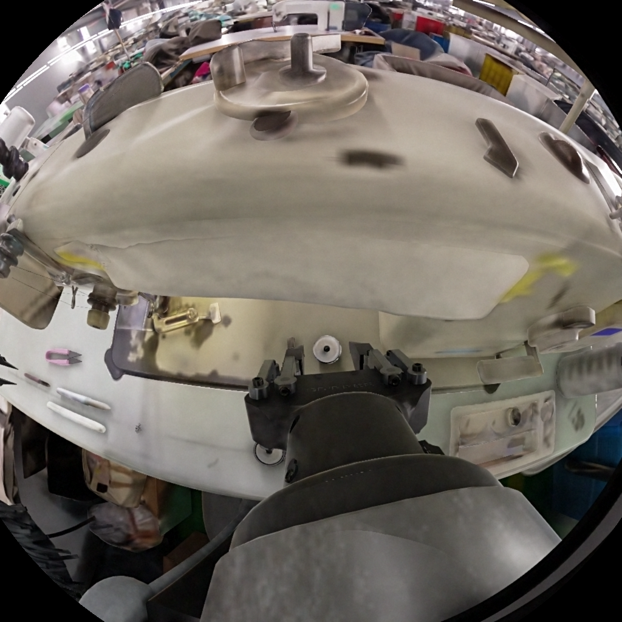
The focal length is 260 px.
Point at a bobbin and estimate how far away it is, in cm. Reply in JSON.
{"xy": [331, 343], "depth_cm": 23.9}
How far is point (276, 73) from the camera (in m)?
0.061
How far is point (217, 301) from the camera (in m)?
0.278
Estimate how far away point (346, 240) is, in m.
0.072
